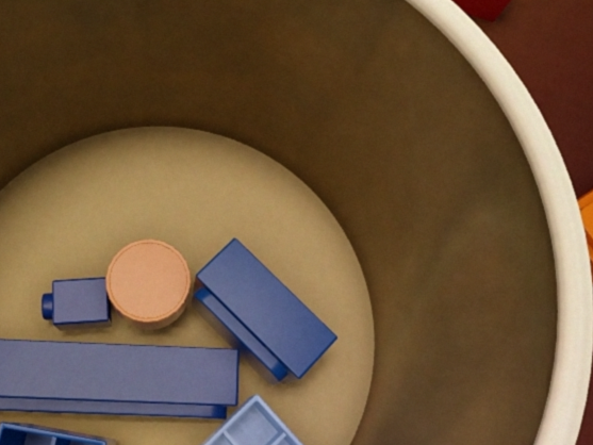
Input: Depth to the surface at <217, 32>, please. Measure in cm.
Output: 20.1
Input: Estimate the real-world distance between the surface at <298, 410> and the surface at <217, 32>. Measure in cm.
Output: 13.5
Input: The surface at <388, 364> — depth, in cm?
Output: 23.8
